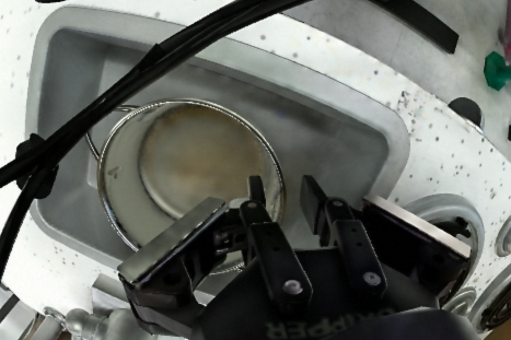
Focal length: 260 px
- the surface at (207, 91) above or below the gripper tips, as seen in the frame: Above
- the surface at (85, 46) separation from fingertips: 17.9 centimetres
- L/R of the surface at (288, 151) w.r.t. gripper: Right
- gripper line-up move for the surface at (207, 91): 5.1 centimetres to the left; 5.7 centimetres up
